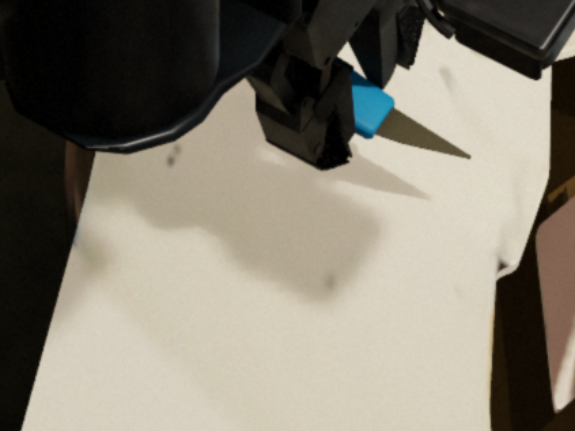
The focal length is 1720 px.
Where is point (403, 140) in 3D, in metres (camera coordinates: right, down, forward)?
(0.057, -0.037, 0.842)

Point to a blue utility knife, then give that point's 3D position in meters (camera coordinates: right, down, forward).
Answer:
(371, 105), at (0.041, -0.054, 0.842)

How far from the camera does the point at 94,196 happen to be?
0.904 metres

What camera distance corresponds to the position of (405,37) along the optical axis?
81.5 cm

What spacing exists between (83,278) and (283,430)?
0.131m

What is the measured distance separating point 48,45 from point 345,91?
24.8 cm

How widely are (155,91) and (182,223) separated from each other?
1.059ft

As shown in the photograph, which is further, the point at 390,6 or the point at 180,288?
the point at 180,288

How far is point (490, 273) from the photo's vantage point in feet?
2.900

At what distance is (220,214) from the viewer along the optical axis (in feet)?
2.949

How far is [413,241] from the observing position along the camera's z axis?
891 millimetres

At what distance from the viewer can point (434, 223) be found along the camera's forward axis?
0.894m

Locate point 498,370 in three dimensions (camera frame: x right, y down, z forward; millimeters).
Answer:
(120, 88, 975)

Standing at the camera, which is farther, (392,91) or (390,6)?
(392,91)

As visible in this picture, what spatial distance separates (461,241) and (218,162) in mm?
135

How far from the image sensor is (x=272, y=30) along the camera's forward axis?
0.626 m

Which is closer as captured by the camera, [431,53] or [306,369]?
[306,369]

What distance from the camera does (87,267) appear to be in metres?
0.891
